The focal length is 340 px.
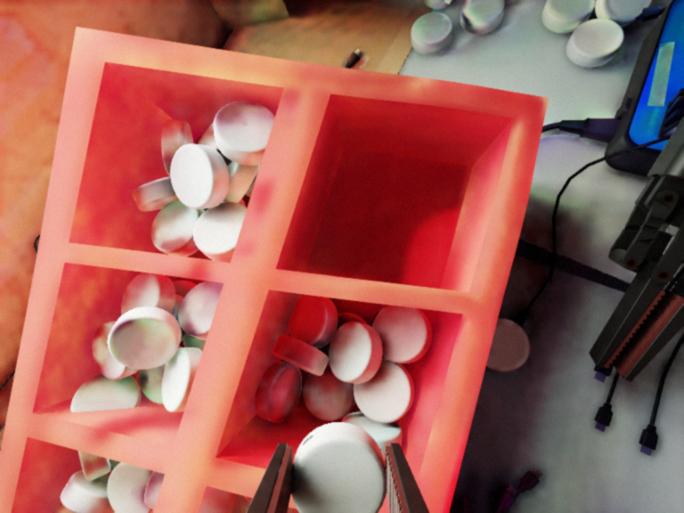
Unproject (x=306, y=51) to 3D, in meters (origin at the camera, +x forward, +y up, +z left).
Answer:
(0.466, 0.284, 0.049)

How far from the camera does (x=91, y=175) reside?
0.253 meters

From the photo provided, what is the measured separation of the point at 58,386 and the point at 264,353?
0.176 metres

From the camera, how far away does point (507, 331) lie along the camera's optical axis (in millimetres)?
317

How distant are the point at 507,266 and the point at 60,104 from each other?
0.473 m

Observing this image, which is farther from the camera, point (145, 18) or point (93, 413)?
point (145, 18)

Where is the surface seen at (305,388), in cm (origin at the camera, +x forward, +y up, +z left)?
(31.0, -12.2, 3.4)

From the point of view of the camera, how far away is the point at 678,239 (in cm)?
22.2

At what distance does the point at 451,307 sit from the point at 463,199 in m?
0.138

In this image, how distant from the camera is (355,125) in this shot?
280 mm

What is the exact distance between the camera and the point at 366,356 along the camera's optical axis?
0.264 meters

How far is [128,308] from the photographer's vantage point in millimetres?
287

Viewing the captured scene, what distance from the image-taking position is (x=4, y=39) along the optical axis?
12.25 inches

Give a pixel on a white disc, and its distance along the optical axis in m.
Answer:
[335,462], 0.168 m

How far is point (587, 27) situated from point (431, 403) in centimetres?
42.5

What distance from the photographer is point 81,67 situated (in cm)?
23.9

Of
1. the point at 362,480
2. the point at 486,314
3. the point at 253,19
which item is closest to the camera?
the point at 362,480

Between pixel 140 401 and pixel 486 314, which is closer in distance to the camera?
pixel 486 314
